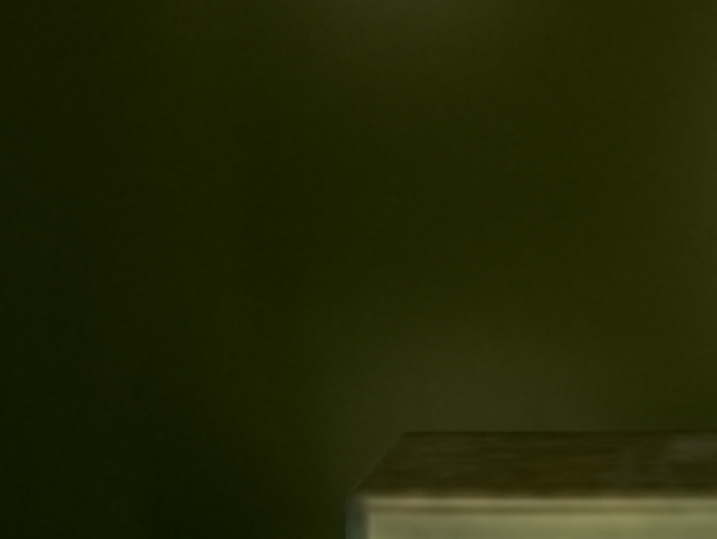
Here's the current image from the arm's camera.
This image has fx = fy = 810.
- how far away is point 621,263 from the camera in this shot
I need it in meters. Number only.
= 0.124
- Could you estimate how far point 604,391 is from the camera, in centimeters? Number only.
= 12.3
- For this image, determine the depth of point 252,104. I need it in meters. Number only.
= 0.133
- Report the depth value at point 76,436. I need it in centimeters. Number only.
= 13.5
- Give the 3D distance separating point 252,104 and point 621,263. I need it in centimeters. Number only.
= 6.6
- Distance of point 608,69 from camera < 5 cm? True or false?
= false
